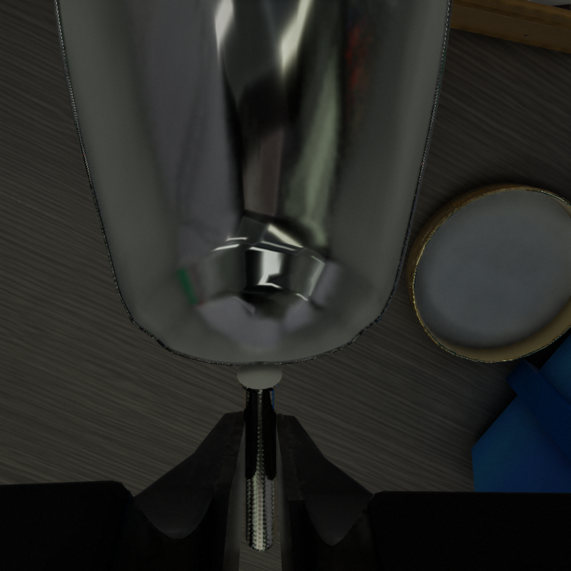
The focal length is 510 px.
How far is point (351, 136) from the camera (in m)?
0.102
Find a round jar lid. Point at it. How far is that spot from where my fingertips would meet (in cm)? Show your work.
Where the fingertips would meet: at (260, 410), depth ≈ 13.9 cm
Round jar lid: at (508, 291), depth ≈ 24.5 cm
Ahead = object depth − fingertip depth = 24.5 − 13.9 = 10.6 cm
Right of the fingertips ≈ 11.4 cm
Down from the fingertips ≈ -3.1 cm
Straight-line distance = √(ahead² + right² + down²) = √(10.6² + 11.4² + (-3.1)²) = 15.9 cm
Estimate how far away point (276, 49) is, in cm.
9.5
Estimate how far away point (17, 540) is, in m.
0.030
